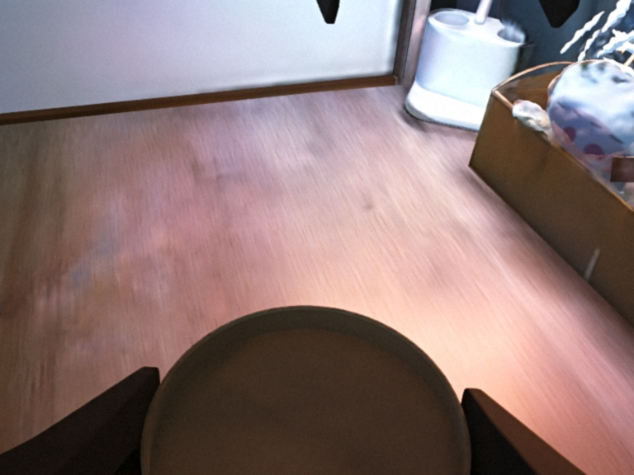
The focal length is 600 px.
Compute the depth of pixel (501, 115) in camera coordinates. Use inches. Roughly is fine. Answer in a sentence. From the lens, pixel (501, 115) is about 18 inches away.
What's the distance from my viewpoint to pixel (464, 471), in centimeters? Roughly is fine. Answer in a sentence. The camera is separated from pixel (464, 471) by 10 centimeters.
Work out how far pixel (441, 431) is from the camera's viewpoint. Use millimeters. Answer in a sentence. From the lens, pixel (441, 431) is about 110 millimeters away.
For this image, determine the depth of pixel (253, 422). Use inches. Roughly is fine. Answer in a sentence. The range from the camera to pixel (253, 422) is 4 inches.
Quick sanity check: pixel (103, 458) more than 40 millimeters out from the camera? Yes
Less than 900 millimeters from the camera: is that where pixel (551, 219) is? Yes
